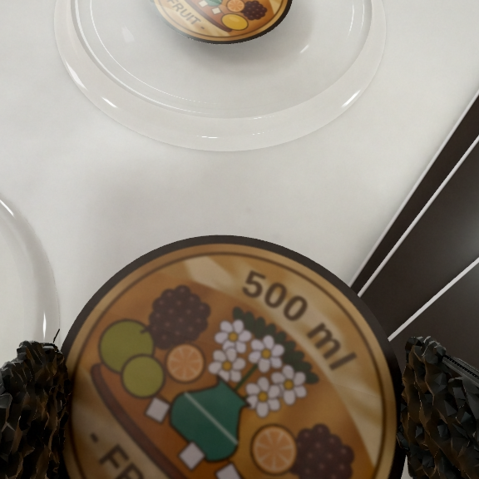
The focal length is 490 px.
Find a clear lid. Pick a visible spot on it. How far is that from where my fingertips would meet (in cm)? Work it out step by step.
Where the fingertips would meet: at (230, 370), depth ~ 8.8 cm
Clear lid: at (136, 63), depth ~ 20.8 cm
Forward = object depth - fingertip depth = 20.8 - 8.8 = 12.0 cm
Right of the fingertips ~ -3.1 cm
Down from the fingertips ~ -9.8 cm
Distance = sqrt(forward**2 + right**2 + down**2) = sqrt(12.0**2 + (-3.1)**2 + (-9.8)**2) = 15.8 cm
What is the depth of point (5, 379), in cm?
6.5
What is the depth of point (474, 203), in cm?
18.8
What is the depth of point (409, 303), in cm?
17.3
